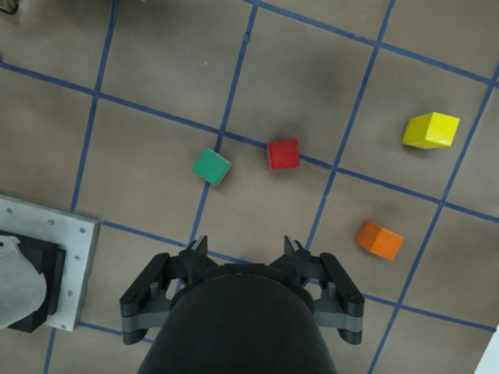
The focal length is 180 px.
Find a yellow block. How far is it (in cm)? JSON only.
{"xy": [419, 132], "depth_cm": 32.7}
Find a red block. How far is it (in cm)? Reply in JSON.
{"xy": [281, 154], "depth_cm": 31.3}
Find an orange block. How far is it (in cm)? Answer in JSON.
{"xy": [386, 248], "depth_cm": 33.5}
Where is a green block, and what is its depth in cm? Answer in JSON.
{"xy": [212, 171], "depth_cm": 31.5}
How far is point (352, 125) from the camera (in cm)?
35.7
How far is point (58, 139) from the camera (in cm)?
35.4
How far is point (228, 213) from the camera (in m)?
0.38
